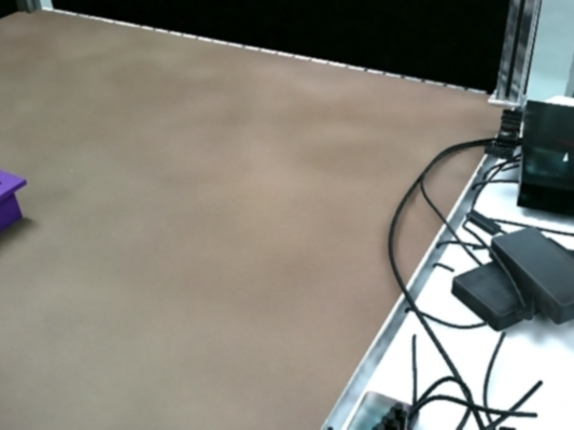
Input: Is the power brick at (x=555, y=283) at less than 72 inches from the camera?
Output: Yep.
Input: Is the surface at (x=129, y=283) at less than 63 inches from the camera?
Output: Yep.
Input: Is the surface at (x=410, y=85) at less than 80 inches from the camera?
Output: Yep.
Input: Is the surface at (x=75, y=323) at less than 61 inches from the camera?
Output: Yep.
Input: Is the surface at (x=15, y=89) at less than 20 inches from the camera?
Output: Nope.
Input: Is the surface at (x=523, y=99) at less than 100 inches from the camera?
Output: Yep.
